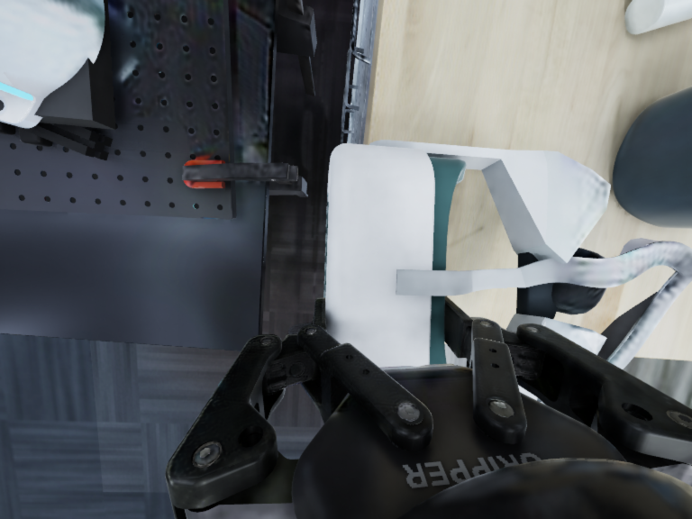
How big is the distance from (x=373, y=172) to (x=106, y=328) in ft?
1.198

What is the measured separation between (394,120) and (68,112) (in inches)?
11.28

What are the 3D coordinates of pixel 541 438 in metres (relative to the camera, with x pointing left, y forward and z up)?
(-0.051, 0.066, -0.046)

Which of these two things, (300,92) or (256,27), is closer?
(256,27)

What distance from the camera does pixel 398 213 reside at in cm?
13.7

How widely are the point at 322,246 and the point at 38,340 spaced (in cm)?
134.7

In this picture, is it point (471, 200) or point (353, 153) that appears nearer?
point (353, 153)

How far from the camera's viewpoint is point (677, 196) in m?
0.231

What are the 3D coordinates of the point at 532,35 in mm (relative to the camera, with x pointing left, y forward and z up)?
(-187, 253, 224)

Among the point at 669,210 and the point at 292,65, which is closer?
the point at 669,210

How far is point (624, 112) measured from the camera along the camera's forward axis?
0.269m

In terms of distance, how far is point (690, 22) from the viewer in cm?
25.8

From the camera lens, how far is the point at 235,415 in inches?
2.76

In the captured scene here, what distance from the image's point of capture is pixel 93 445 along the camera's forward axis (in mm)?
1237

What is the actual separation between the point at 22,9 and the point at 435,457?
1.101 ft

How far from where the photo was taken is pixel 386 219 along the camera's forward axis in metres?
0.136

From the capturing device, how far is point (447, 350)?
124.9cm
